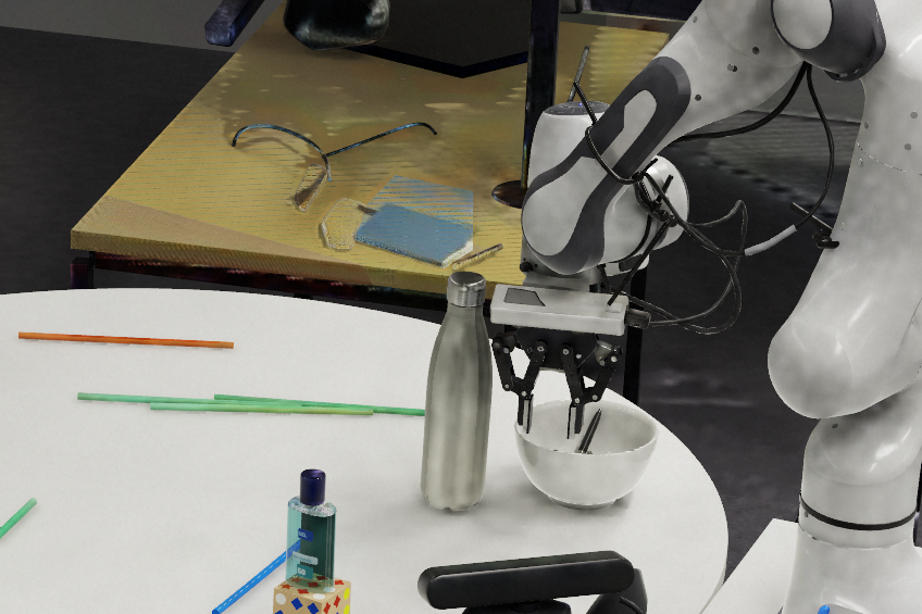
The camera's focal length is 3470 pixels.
Input: In this image, is the teal hand sanitizer bottle at <312, 522> narrower than 0.026m? Return a boolean.
Output: False
Input: How big is the metal bottle at <446, 473> along its longest side, in metres?
Output: 0.22m.
Input: How much is the width of the metal bottle at <446, 473>, in metres?
Output: 0.07m.
